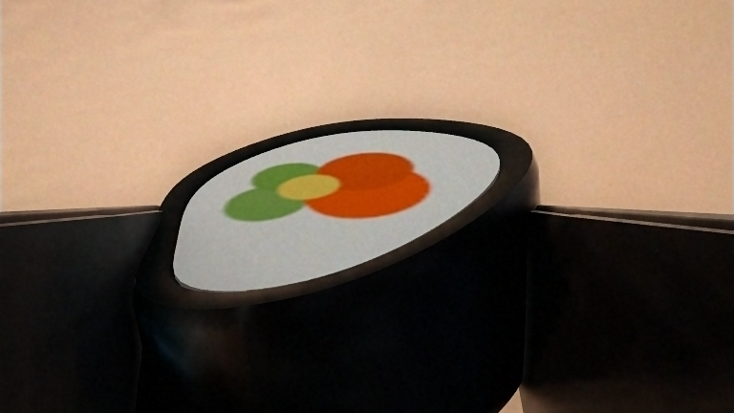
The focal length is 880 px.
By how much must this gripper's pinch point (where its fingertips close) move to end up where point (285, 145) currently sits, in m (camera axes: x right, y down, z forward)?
(-0.005, -0.010, 0.004)

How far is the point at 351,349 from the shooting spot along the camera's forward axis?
0.065 m

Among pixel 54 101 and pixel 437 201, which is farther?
pixel 54 101

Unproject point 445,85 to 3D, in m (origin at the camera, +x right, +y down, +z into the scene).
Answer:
(0.012, -0.018, 0.130)

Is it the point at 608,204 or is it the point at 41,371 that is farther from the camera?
the point at 608,204

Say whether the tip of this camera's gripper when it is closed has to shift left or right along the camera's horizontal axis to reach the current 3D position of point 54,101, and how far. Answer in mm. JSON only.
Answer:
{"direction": "left", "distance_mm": 40}

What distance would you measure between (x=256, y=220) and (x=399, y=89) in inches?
2.35

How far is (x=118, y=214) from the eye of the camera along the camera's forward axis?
0.067 metres

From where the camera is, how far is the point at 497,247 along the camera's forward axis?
7.3cm

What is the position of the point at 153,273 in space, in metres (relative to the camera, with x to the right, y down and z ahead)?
(-0.016, 0.005, 0.068)

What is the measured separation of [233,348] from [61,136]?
7.1 cm

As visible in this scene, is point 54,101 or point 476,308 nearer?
point 476,308

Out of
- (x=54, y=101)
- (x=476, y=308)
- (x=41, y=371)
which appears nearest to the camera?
(x=41, y=371)

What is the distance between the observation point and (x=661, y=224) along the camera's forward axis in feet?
0.153

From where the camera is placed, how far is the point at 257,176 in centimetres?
8.3

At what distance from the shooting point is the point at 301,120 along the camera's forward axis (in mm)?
126

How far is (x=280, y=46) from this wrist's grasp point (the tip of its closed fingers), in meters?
0.051

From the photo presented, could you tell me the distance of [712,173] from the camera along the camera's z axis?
133 millimetres

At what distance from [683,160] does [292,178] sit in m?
0.075

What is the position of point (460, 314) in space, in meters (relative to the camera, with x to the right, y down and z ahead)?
(0.007, 0.009, 0.071)

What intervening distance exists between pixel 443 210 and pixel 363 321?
13 mm

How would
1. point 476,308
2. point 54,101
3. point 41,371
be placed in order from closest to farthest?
point 41,371 < point 476,308 < point 54,101

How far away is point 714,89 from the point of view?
136mm

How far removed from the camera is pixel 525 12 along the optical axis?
0.441ft

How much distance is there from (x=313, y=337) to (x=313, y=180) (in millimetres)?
22

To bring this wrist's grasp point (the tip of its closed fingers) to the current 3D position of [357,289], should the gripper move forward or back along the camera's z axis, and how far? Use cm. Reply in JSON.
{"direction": "back", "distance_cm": 2.3}

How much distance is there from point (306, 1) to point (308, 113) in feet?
0.057
